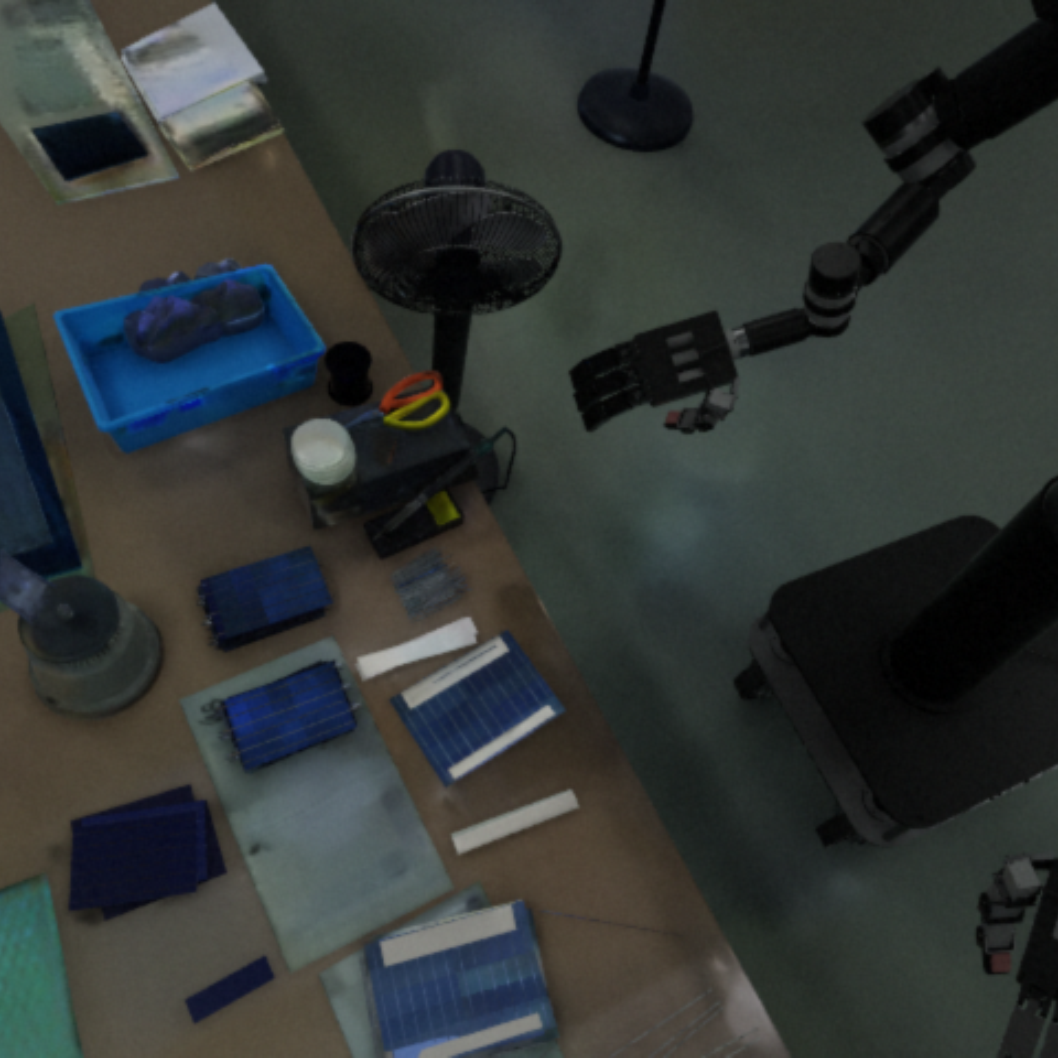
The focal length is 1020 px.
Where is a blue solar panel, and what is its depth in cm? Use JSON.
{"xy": [483, 713], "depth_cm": 149.0}
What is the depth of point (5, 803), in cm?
135.4
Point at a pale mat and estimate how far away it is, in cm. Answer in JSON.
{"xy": [314, 825], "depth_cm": 138.2}
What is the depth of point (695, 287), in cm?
301.8
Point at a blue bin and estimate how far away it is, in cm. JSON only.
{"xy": [188, 397], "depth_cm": 159.0}
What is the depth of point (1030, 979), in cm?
101.3
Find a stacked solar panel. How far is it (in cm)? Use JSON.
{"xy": [503, 986], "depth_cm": 129.8}
